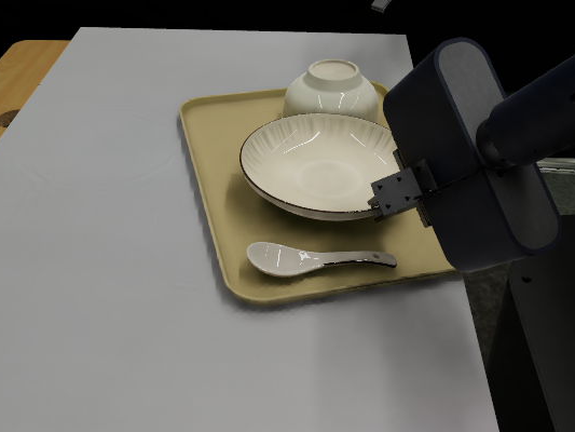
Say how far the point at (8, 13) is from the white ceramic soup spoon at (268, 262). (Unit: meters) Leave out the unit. 1.6
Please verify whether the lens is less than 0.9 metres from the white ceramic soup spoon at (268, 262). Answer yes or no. Yes.
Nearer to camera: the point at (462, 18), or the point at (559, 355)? point at (559, 355)
